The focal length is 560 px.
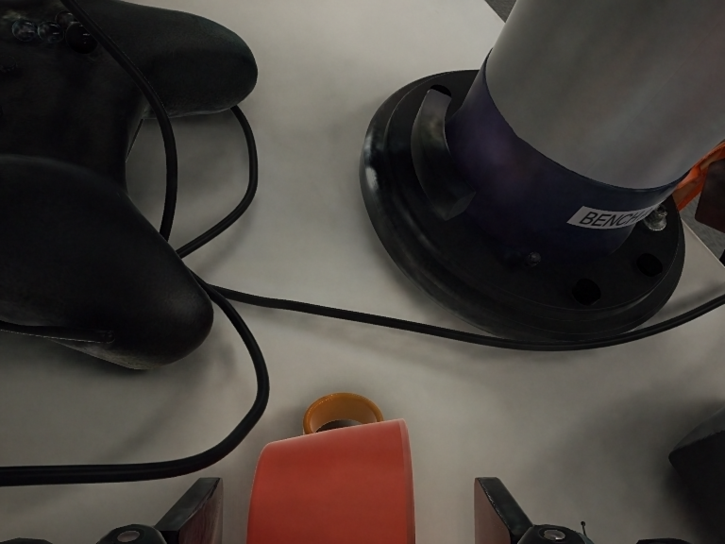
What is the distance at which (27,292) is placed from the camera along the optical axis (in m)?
0.164

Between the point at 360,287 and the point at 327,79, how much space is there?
0.126 metres

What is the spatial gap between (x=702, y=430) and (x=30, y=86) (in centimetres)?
27.2

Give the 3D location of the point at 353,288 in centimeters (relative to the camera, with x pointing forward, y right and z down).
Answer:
(23.0, -0.4, 0.7)

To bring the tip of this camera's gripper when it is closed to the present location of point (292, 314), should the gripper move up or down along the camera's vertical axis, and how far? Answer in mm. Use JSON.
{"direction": "up", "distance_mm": 50}

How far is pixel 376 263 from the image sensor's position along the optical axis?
239mm

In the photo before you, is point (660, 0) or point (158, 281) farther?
point (158, 281)

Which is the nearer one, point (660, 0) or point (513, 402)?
point (660, 0)

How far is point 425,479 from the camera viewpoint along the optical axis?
0.640 ft

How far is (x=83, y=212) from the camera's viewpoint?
0.167 meters

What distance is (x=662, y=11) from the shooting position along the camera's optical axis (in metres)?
0.152

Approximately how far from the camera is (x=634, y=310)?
0.793 ft

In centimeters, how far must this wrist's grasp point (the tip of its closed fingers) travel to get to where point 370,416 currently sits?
3.5

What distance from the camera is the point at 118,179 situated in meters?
0.187

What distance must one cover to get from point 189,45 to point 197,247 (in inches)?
3.33

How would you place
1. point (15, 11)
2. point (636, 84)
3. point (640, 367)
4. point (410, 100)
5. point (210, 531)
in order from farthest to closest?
point (410, 100)
point (640, 367)
point (15, 11)
point (636, 84)
point (210, 531)

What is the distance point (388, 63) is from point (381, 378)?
0.187 metres

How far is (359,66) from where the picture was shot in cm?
30.7

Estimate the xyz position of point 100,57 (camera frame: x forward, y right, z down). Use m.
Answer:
(0.211, -0.099, -0.081)

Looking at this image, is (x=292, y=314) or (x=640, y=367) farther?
(x=640, y=367)

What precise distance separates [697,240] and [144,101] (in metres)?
0.274

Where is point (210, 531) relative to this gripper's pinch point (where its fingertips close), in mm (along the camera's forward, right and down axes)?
(-25, -32, -4)

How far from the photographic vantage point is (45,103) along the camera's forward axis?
19.0 centimetres

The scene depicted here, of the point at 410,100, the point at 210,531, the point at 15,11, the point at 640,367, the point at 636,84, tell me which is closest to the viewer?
the point at 210,531

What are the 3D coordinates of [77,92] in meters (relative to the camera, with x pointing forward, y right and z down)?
(0.200, -0.101, -0.064)

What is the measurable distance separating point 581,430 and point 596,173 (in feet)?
0.323

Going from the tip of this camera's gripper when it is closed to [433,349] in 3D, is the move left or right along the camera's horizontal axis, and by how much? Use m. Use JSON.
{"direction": "right", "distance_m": 0.033}
